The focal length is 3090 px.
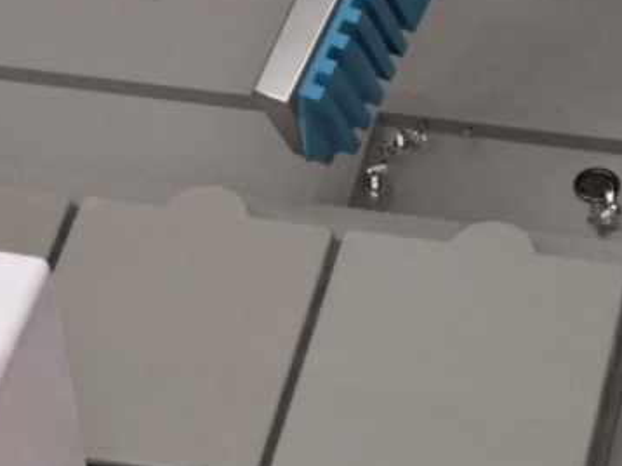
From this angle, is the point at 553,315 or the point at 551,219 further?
the point at 551,219

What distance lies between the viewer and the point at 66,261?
434mm

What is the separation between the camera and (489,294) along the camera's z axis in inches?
16.73

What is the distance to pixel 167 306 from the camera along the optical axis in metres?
0.427

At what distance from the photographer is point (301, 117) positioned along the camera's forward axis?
0.421m

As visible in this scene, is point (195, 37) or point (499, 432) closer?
point (499, 432)

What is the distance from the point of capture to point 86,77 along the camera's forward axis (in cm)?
47.2

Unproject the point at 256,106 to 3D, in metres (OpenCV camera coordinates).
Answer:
(-0.008, -0.019, 0.468)

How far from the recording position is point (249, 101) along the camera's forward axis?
0.467 m

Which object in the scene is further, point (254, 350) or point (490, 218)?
point (490, 218)

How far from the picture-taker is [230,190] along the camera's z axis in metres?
0.442

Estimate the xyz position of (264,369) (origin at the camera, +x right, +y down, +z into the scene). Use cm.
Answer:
(-0.6, 1.8, 41.8)

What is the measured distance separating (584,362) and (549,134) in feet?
0.173

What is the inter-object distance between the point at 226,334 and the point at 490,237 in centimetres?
4.0

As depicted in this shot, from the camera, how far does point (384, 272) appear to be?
0.429 m

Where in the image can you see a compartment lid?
(372, 414)

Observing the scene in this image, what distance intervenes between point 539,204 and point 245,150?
4.5 centimetres

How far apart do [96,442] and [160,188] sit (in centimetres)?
5.1
